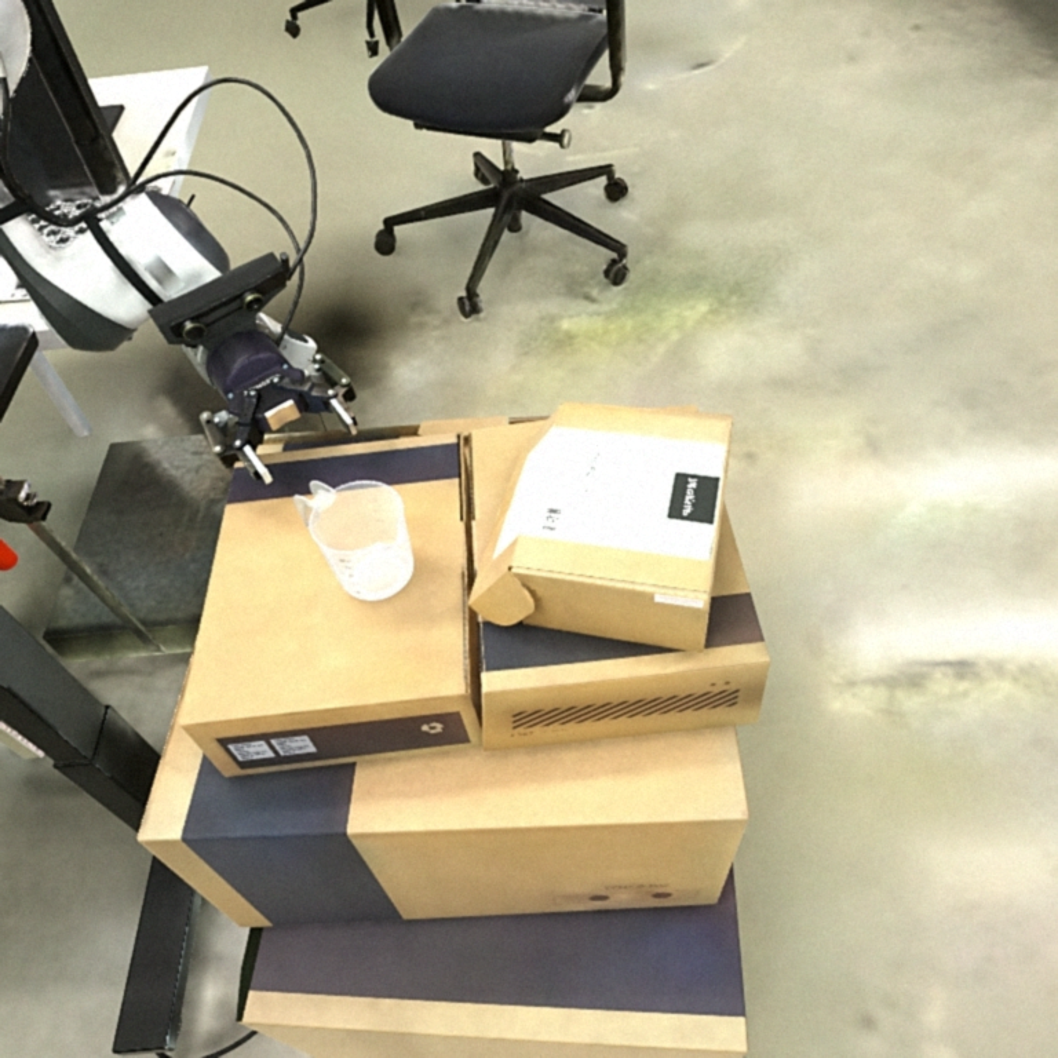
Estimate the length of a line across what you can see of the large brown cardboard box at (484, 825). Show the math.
Actual size ~ 55.2 cm
Opposite edges: (155, 776), (731, 863)
Size in the image = sqrt((731 - 155)**2 + (863 - 776)**2) = 583 px
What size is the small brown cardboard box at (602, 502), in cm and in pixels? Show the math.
Actual size ~ 21.4 cm
Opposite edges: (585, 633), (615, 405)
Size in the image = sqrt((615 - 585)**2 + (633 - 405)**2) = 230 px
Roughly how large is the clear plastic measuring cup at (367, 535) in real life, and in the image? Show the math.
Actual size ~ 10.5 cm
Opposite edges: (338, 487), (399, 589)
Size in the image = sqrt((399 - 338)**2 + (589 - 487)**2) = 119 px
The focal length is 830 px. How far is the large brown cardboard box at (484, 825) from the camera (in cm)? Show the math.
Depth = focal length * actual size / size in the image = 830 * 55.2 / 583 = 78.6 cm
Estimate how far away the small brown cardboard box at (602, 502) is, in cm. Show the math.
Depth = focal length * actual size / size in the image = 830 * 21.4 / 230 = 77.2 cm
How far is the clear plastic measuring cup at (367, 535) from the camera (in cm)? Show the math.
Depth = focal length * actual size / size in the image = 830 * 10.5 / 119 = 73.2 cm
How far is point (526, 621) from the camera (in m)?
0.717
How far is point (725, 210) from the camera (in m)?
2.392
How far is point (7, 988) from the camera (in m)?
1.227
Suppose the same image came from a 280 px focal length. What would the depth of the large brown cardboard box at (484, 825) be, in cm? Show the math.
Depth = focal length * actual size / size in the image = 280 * 55.2 / 583 = 26.5 cm
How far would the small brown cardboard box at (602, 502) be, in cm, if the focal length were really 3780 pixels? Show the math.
Depth = focal length * actual size / size in the image = 3780 * 21.4 / 230 = 351.7 cm
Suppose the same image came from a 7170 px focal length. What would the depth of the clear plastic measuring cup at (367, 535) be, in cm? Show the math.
Depth = focal length * actual size / size in the image = 7170 * 10.5 / 119 = 632.6 cm
